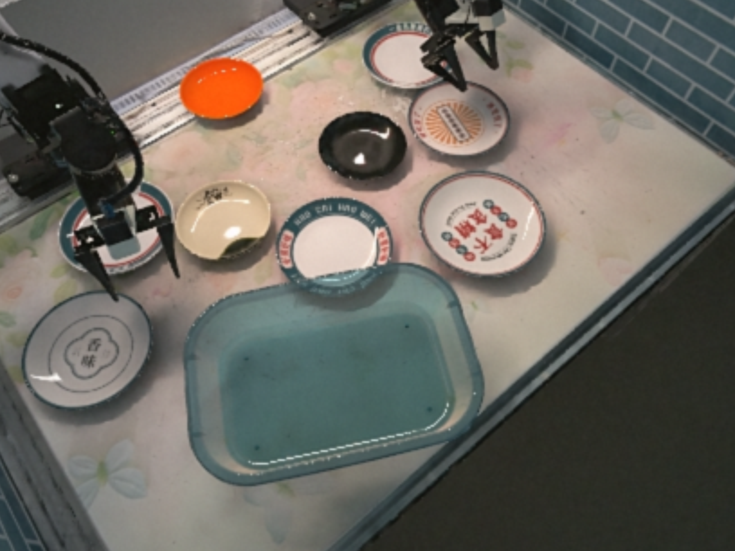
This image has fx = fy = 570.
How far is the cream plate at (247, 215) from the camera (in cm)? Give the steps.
Actual size ≈ 15.0 cm
Opposite edges: (175, 219), (269, 219)
Size in the image = 269 - 175 = 94 px
Depth = focal length × actual size / size in the image = 570 × 15.0 / 94 = 91.0 cm
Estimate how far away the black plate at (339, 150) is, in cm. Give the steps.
Actual size ≈ 15.1 cm
Opposite edges: (319, 145), (406, 145)
Size in the image = 406 - 319 = 87 px
Depth = focal length × actual size / size in the image = 570 × 15.1 / 87 = 98.9 cm
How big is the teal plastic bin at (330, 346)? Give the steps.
Actual size ≈ 36.7 cm
Opposite edges: (185, 401), (473, 343)
Size in the image = √((473 - 185)² + (401 - 343)²) = 294 px
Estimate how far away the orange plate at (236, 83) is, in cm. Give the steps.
Actual size ≈ 15.1 cm
Opposite edges: (180, 88), (262, 88)
Size in the image = 262 - 180 = 82 px
Depth = focal length × actual size / size in the image = 570 × 15.1 / 82 = 105.0 cm
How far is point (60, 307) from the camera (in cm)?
83.3
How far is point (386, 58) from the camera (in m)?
1.090
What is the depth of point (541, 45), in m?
1.113
